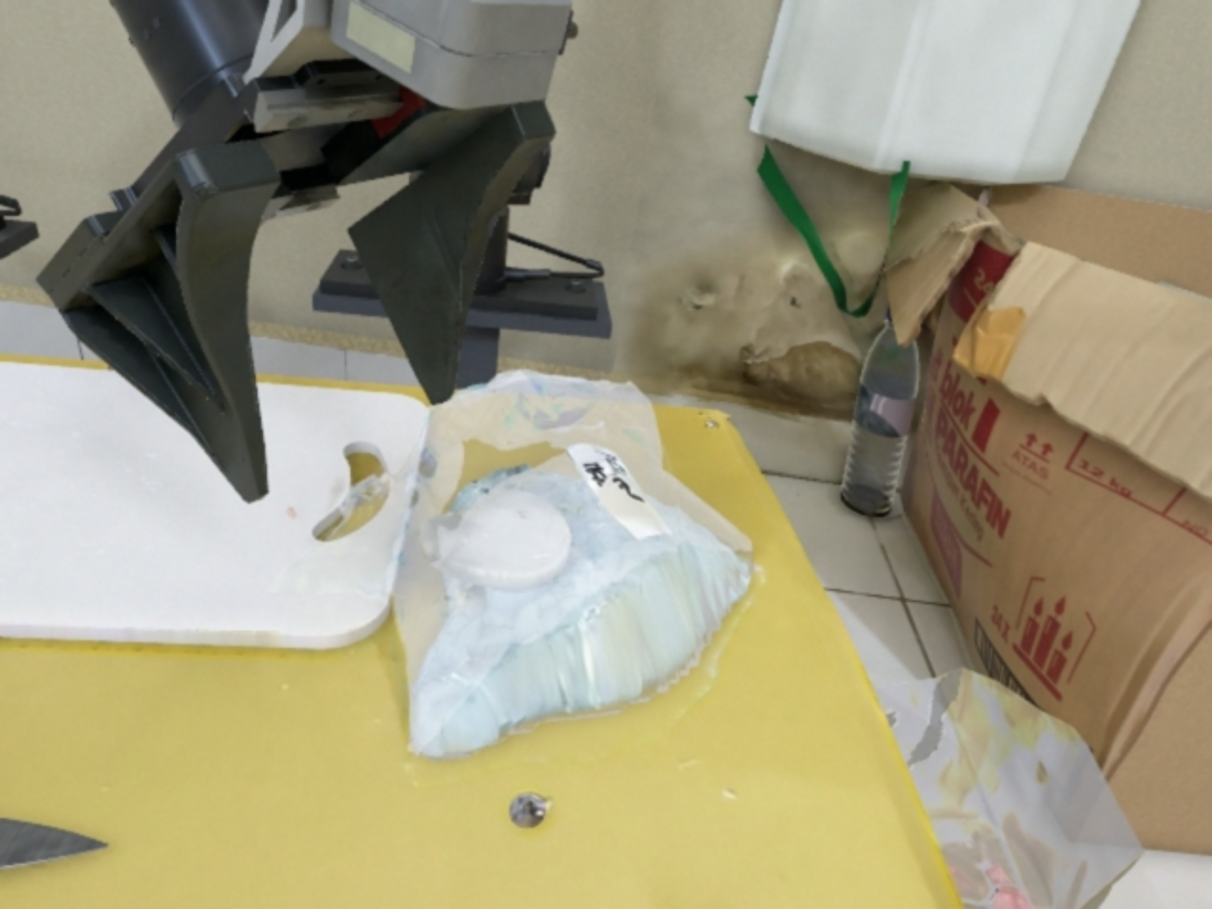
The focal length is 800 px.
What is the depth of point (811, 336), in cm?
85.9
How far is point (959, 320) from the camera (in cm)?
62.1
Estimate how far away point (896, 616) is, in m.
0.754
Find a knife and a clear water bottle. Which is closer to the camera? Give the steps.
Knife: at (29, 847), depth ≈ 23.8 cm
Clear water bottle: at (881, 457), depth ≈ 85.4 cm
Compare the depths: 23.8 < 85.4
Closer to the camera: knife
